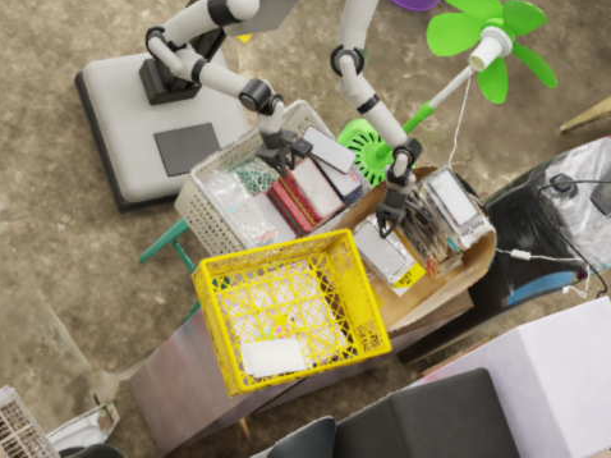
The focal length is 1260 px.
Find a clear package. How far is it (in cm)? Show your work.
Pixel: (382, 264)
Opposite edges: (357, 227), (412, 284)
Apparent size = sqrt((412 - 357)^2 + (284 - 227)^2) = 79 px
True size: about 21.0 cm
Distance = focal length * true size / apparent size = 1260 * 21.0 / 79 = 334.9 cm
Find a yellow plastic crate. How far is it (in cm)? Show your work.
Pixel: (344, 288)
Opposite edges: (208, 330), (370, 287)
Apparent size = sqrt((370 - 208)^2 + (330 - 287)^2) = 168 px
True size: about 40.4 cm
Distance = focal length * true size / apparent size = 1260 * 40.4 / 168 = 303.0 cm
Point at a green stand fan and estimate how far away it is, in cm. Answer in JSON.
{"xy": [500, 36], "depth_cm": 368.9}
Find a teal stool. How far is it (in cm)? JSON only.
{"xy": [177, 227], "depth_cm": 368.8}
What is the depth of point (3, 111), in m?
3.971
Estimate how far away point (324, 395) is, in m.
4.020
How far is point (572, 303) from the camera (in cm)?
450.0
